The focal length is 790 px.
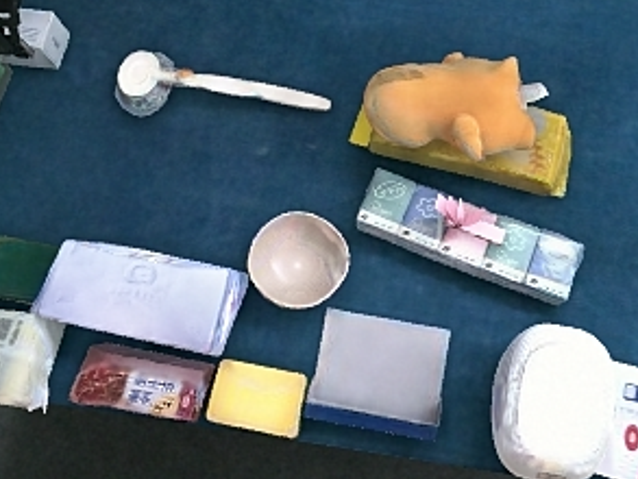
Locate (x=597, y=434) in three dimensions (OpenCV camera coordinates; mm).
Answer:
(291, 202, 825)

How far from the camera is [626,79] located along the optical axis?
1.05 m

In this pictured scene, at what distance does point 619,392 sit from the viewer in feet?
3.06

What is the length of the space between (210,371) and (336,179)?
29.1 centimetres

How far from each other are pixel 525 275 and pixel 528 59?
12.64 inches

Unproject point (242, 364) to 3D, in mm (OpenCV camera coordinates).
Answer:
(-90, 147, 959)

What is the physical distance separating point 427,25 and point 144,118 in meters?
0.42

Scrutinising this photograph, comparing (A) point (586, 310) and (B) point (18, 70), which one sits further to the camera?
(B) point (18, 70)

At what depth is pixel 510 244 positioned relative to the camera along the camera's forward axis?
95.9cm

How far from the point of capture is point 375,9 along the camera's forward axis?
43.55 inches

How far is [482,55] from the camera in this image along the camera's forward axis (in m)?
1.08

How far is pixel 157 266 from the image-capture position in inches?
36.80

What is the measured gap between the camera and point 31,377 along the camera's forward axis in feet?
3.07

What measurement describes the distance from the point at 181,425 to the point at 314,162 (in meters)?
0.88

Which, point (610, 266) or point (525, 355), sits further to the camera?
point (610, 266)

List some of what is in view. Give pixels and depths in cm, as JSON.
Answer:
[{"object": "lavender tissue pack", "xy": [210, 297], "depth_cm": 92.9}, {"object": "large pale green pack", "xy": [20, 369], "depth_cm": 93.0}, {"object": "orange plush toy", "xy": [477, 105], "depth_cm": 91.2}, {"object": "white rounded container", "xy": [547, 379], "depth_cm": 84.1}]

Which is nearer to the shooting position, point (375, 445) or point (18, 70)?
point (375, 445)

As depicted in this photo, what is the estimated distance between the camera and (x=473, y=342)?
0.98 m
